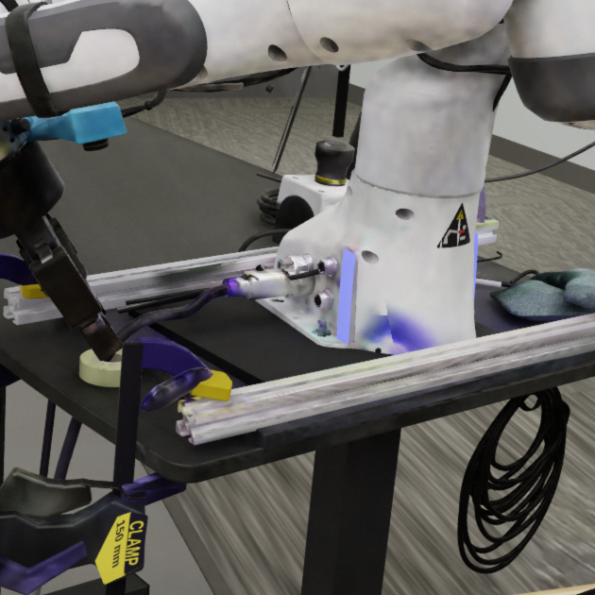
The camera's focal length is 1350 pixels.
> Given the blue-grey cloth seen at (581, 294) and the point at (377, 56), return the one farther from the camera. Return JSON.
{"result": "blue-grey cloth seen at (581, 294)"}
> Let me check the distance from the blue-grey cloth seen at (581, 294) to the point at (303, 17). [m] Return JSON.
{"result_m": 0.58}
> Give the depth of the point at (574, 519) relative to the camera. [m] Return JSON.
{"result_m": 2.88}
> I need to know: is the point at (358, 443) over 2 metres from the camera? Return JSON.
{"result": false}
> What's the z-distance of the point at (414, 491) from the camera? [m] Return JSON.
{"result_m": 2.94}
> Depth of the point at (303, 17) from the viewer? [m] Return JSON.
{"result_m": 0.73}
